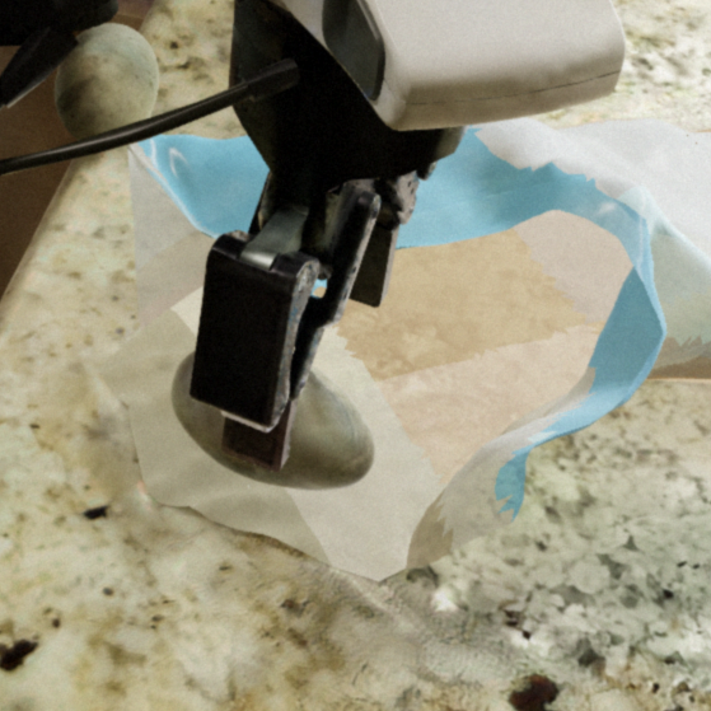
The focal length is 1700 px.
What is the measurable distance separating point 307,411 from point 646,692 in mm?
176

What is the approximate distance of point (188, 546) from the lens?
0.697 m

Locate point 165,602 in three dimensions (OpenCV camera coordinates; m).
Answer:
(-0.075, 0.098, 0.675)

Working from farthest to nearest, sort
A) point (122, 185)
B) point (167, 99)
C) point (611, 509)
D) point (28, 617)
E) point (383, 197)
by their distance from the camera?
point (167, 99) > point (122, 185) > point (611, 509) > point (28, 617) > point (383, 197)

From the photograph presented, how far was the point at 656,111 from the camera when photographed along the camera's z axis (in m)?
0.962

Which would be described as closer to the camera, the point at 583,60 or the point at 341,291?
the point at 583,60

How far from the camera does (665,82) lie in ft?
3.229

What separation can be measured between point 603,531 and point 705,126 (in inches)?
12.52

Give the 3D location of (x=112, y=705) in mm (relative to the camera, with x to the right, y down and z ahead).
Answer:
(-91, 132, 637)

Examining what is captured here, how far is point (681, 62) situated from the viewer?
1.001 m

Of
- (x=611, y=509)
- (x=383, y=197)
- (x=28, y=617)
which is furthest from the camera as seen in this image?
(x=611, y=509)

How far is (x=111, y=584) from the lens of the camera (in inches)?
26.69

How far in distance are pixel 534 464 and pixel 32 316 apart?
0.239 m

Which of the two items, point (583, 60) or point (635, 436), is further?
point (635, 436)

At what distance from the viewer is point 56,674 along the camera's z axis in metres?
0.644

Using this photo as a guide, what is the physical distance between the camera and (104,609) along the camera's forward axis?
66.9 centimetres

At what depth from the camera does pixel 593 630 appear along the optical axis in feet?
2.265

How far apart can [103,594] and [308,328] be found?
0.661 feet

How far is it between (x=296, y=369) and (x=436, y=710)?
0.191 metres

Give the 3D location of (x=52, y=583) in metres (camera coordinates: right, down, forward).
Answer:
(-0.120, 0.091, 0.675)

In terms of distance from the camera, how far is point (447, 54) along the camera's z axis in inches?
16.00

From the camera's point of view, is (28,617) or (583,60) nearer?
(583,60)

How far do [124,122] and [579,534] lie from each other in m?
0.311
